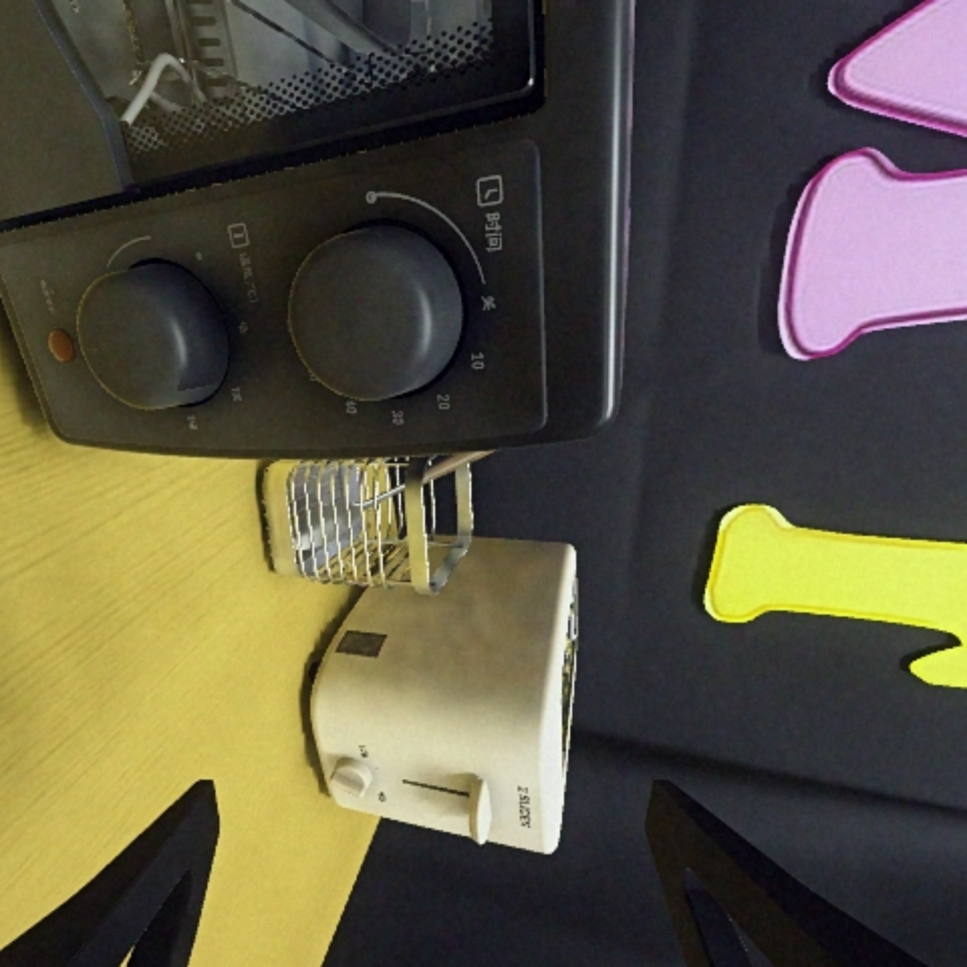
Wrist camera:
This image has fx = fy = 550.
With the gripper as reference, the silver wire basket near [339, 484] sits to the left.
Out of the white toaster near [484, 736] and the spot at pixel [131, 609], the TCP is closer to the spot at pixel [131, 609].
The gripper's remaining advance to be level with the silver wire basket near [339, 484] is 29 centimeters.
In the pointing direction, the distance still to close between the jaws and the spot at pixel [369, 409] is 5 centimeters.
The lateral correction needed for the spot at pixel [369, 409] is to the left.
